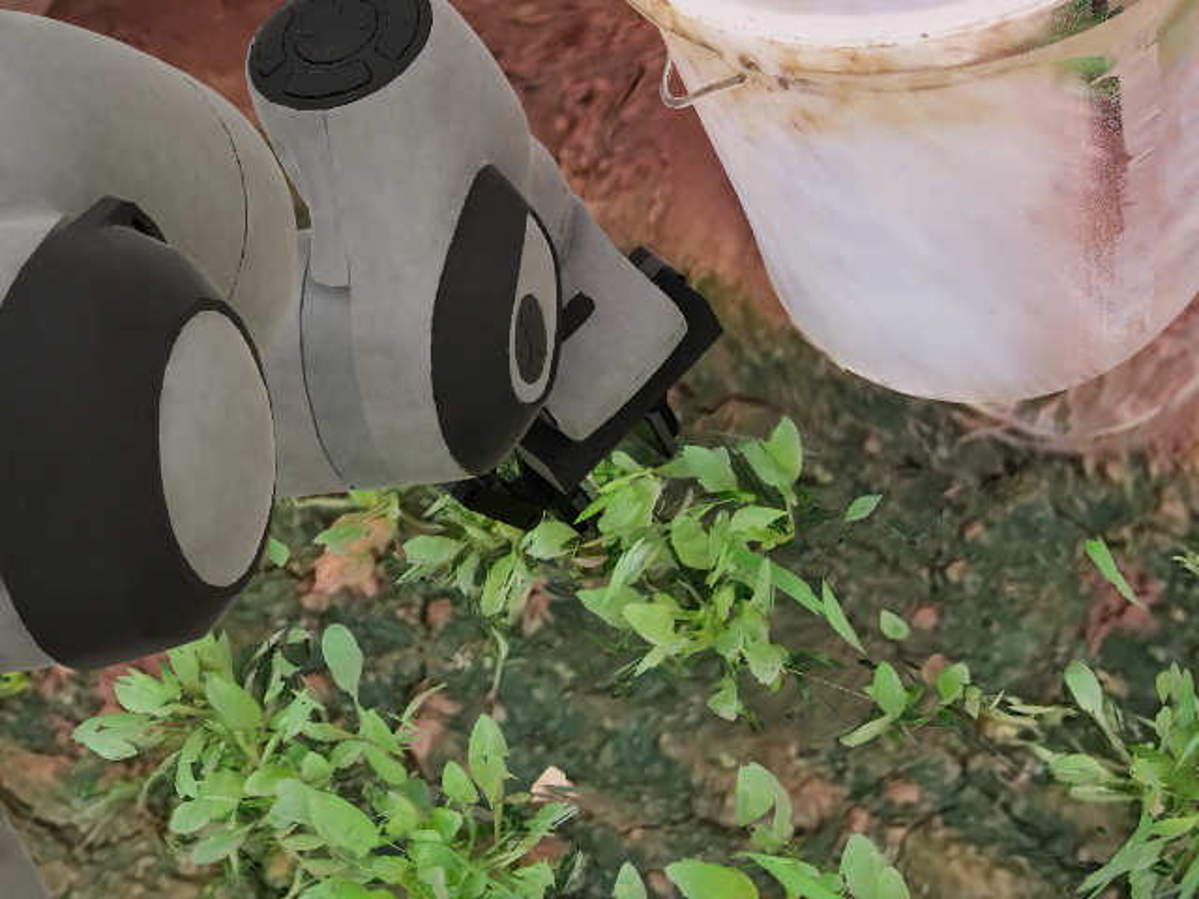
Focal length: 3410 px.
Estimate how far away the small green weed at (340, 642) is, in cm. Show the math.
Actual span ≈ 2.4 cm
Opposite edges: (340, 624), (340, 677)
Span in pixels = 677 − 624 = 53 px
Distance = focal length × actual span / span in pixels = 3410 × 2.4 / 53 = 154.4 cm
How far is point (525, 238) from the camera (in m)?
1.21
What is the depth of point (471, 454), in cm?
119.6
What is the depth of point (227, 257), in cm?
95.3
